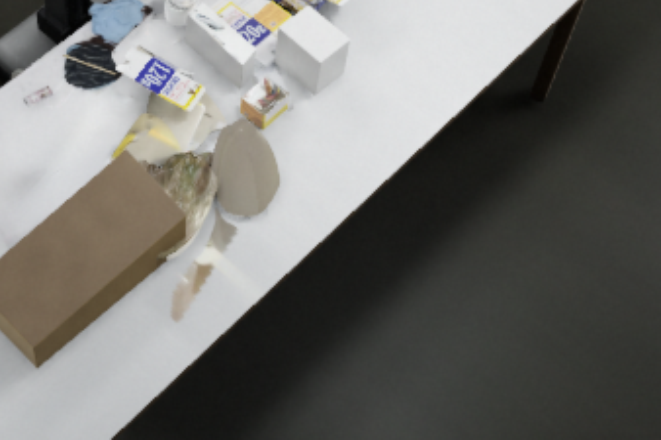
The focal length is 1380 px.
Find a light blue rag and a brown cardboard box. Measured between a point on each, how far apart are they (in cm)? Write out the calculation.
Light blue rag: pixel (110, 20), depth ≈ 368.9 cm
Brown cardboard box: pixel (92, 261), depth ≈ 315.6 cm
Difference across the image ≈ 56.6 cm
Depth difference = 368.9 − 315.6 = 53.3 cm
Distance = √(difference across the image² + depth difference²) = √(56.6² + 53.3²) = 77.7 cm
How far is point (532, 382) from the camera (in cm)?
391.2
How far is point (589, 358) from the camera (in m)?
3.952
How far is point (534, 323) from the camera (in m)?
4.016
